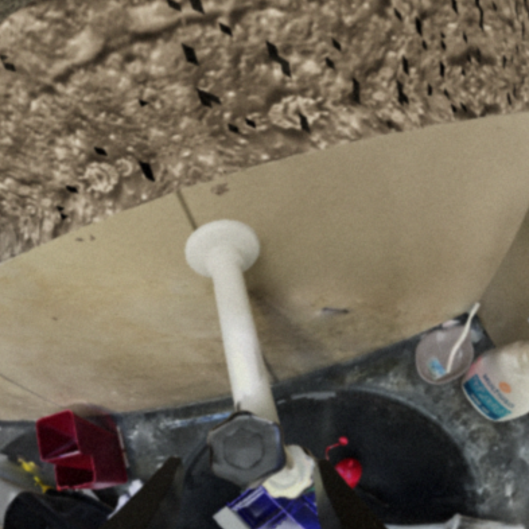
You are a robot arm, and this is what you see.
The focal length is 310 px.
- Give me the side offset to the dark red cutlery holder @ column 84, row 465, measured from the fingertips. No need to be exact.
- 11 inches to the left
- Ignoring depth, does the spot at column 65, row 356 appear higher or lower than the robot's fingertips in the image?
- higher
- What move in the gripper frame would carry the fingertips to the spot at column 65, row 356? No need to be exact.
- 8 inches to the left, then 3 inches down, then 7 inches forward
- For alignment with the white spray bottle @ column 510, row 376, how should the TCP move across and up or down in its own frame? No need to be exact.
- 12 inches to the right, then 4 inches down
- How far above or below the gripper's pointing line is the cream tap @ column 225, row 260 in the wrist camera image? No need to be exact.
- 2 inches up
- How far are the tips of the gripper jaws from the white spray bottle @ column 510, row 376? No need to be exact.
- 13 inches
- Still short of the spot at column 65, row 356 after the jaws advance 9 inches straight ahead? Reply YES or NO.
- NO
